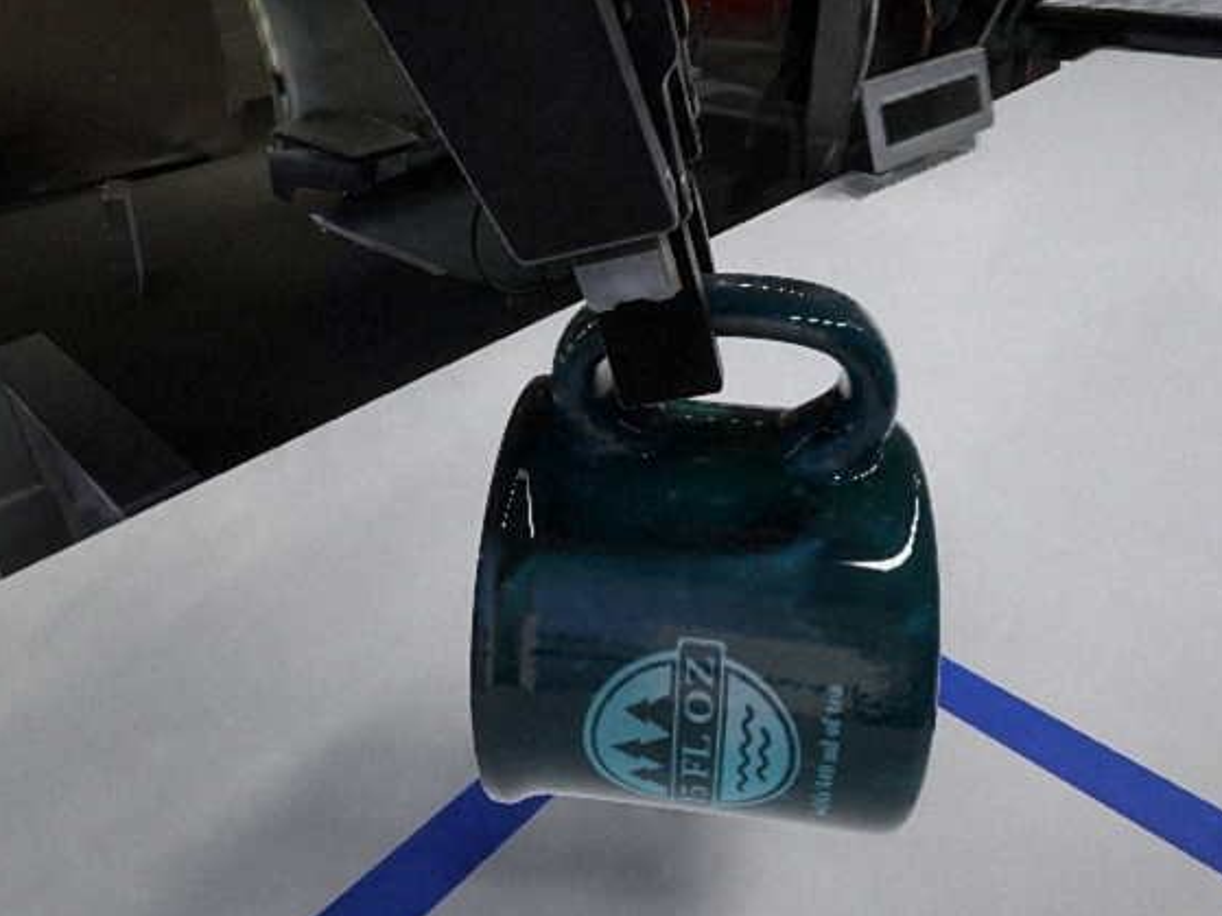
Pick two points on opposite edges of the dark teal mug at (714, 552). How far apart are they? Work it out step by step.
Physical size ~ 11.3 cm
Endpoints: (691, 810), (740, 273)
Size in the image = sqrt((740 - 691)**2 + (810 - 273)**2) = 539 px
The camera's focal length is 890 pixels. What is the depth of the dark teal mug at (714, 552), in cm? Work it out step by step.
Distance from the camera = focal length * physical size / size in the image = 890 * 11.3 / 539 = 18.7 cm
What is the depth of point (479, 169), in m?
0.128
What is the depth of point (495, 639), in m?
0.177
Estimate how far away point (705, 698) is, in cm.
17.4
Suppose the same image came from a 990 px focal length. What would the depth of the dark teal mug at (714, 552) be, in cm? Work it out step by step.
Distance from the camera = focal length * physical size / size in the image = 990 * 11.3 / 539 = 20.8 cm
